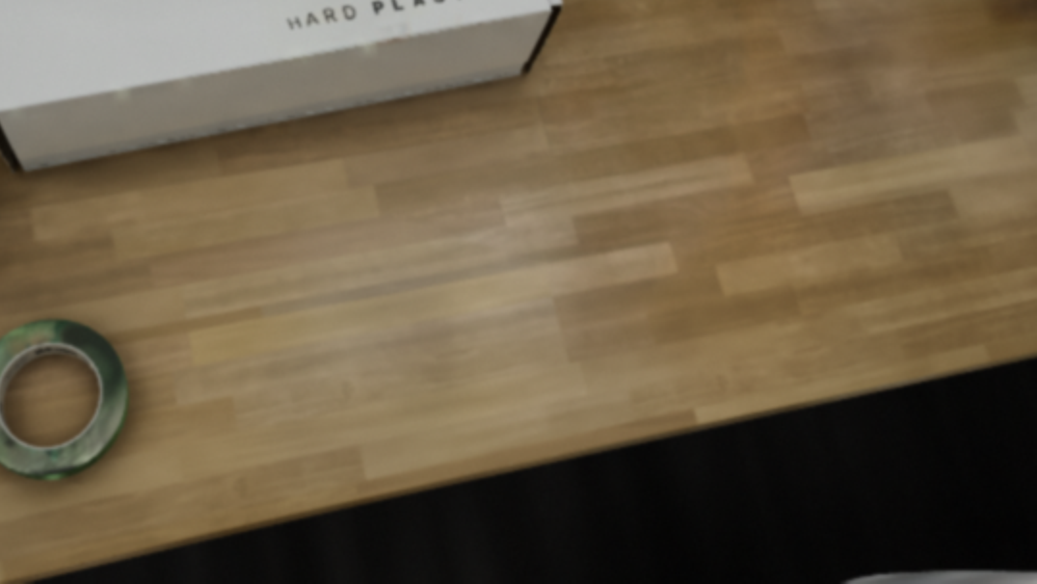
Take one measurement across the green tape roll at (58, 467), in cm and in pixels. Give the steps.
Physical size ≈ 11.1 cm
Opposite edges: (49, 320), (49, 479)
Size in pixels = 479 − 320 = 159 px
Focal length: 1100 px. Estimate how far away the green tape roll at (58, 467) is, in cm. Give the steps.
Depth = focal length × physical size ÷ size in pixels = 1100 × 11.1 ÷ 159 = 76.8 cm
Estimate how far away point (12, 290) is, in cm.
80.6
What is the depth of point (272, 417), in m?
0.80
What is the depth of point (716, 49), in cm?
95.3
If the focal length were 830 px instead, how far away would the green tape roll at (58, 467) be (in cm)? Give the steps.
Depth = focal length × physical size ÷ size in pixels = 830 × 11.1 ÷ 159 = 57.9 cm
